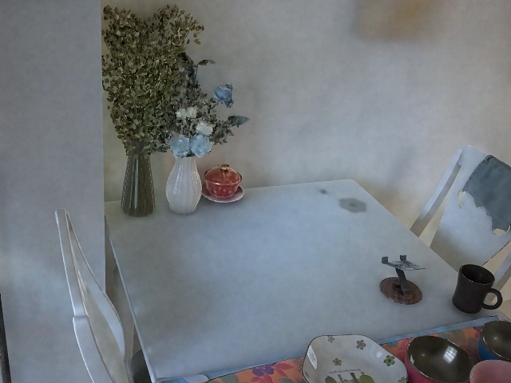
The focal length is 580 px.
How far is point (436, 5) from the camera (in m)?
1.74
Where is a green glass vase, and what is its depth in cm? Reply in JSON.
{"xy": [141, 201], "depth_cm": 151.2}
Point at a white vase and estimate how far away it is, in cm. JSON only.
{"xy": [190, 185], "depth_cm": 153.0}
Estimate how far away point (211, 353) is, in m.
1.13
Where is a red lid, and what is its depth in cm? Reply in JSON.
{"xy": [225, 172], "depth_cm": 162.5}
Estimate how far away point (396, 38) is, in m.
1.75
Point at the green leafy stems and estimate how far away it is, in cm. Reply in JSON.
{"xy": [136, 131], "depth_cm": 143.4}
